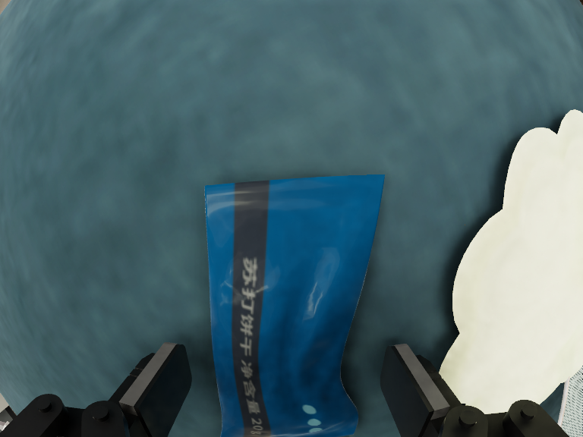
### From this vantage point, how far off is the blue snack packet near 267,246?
3.0 inches

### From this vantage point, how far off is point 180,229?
3.5 inches

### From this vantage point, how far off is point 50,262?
3.7 inches

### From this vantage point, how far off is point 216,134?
3.3 inches

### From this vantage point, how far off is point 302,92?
3.2 inches

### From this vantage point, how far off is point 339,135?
3.2 inches

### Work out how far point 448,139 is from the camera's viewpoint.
3.2 inches

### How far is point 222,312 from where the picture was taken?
3.0 inches

